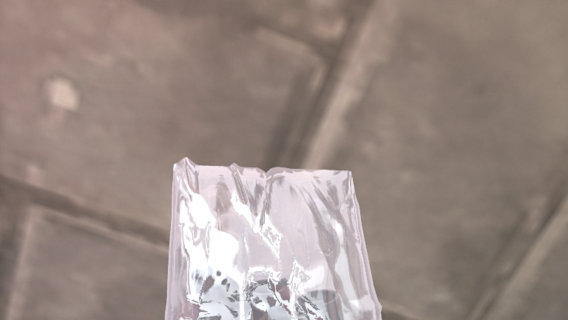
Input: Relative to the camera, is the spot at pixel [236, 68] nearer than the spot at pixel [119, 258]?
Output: Yes.
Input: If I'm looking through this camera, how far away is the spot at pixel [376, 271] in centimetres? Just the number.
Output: 21.7
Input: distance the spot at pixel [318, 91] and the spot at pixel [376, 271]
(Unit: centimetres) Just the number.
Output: 8.3
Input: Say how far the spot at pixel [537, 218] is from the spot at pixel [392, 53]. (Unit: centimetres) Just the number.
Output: 9.1
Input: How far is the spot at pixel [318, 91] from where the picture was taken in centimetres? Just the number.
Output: 18.7
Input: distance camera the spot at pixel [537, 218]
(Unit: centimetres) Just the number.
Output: 20.4
